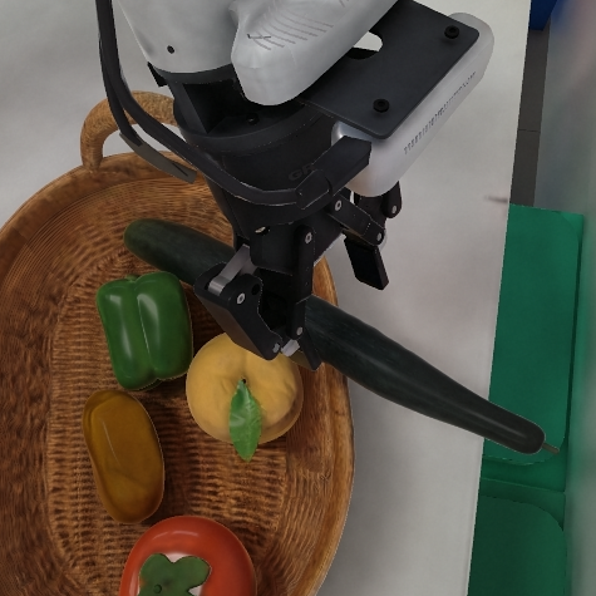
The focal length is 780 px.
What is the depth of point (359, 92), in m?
0.278
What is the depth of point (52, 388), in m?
0.589
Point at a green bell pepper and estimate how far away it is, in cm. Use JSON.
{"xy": [141, 334], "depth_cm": 53.6}
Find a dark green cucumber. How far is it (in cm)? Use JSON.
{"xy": [483, 419], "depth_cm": 45.2}
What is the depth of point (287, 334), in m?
0.425
